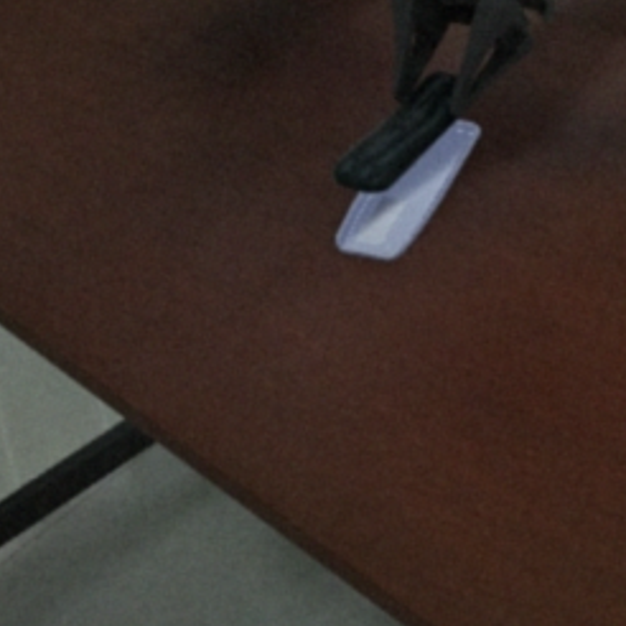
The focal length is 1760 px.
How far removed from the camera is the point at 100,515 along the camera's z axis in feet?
6.767

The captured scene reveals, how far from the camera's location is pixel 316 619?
1910 mm

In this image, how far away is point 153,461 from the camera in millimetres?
2123

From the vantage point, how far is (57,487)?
1.854m

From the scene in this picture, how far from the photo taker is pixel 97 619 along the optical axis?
194.0 centimetres

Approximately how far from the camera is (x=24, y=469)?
80.49 inches

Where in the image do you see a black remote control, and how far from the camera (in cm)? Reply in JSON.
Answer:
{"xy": [410, 123], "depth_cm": 118.8}

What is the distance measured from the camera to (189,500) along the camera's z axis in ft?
6.784
